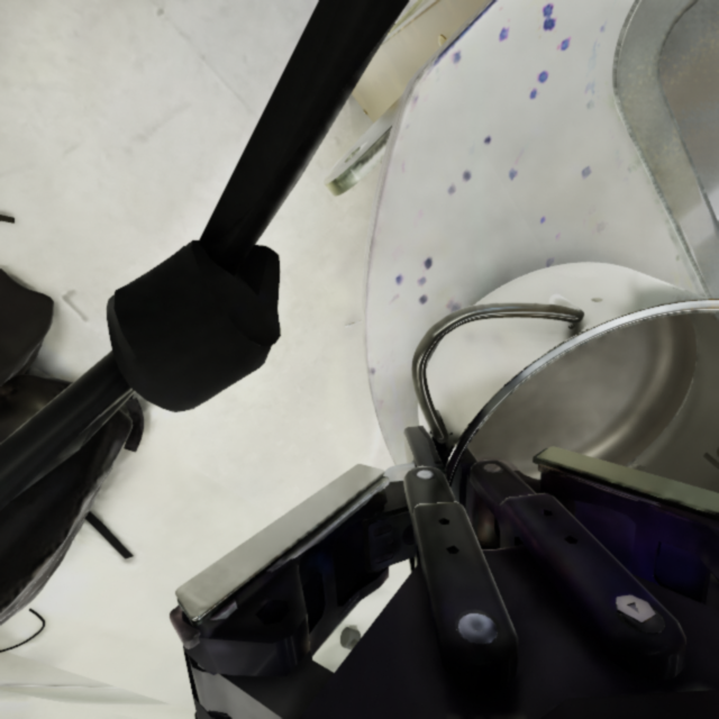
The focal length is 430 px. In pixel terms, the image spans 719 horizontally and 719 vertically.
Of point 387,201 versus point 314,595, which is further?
point 387,201

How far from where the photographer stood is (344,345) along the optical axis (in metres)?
0.823

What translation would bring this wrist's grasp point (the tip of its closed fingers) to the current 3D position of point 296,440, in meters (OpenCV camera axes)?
(-0.163, 0.140, 0.756)

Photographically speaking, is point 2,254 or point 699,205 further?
point 2,254

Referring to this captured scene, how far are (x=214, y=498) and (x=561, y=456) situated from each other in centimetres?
98.6

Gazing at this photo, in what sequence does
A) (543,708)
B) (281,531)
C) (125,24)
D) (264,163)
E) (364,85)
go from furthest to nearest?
(125,24) → (364,85) → (281,531) → (543,708) → (264,163)

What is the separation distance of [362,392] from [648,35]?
2.536ft

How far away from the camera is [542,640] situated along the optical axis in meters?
0.071

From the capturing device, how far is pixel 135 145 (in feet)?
2.035

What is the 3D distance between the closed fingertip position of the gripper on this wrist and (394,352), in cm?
4.1

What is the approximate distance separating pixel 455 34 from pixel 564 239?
8.0 cm

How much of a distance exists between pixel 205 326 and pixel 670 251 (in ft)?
0.640

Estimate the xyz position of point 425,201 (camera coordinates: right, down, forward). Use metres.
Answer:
(0.023, -0.055, 0.152)

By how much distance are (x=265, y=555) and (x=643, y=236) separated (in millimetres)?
176

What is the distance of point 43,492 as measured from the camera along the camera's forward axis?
645 mm

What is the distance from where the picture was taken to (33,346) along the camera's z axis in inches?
26.18

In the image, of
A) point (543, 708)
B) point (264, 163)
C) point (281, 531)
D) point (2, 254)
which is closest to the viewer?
point (264, 163)

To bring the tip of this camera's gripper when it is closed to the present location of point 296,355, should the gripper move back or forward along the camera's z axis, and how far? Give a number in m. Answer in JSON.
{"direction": "forward", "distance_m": 0.652}

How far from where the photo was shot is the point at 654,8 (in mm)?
130

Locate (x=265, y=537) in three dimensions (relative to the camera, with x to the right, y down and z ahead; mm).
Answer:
(-20, 38, 92)

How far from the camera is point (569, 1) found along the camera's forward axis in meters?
0.128

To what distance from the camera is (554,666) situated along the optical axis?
66 mm

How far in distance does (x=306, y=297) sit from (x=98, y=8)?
46.1 centimetres

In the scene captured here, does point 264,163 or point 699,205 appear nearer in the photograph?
point 264,163

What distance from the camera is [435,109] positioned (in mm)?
138

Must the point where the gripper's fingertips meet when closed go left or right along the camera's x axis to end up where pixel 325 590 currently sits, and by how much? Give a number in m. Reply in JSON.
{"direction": "left", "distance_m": 0.035}

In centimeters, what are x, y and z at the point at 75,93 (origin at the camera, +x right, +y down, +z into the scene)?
(-38.2, -35.8, 58.2)
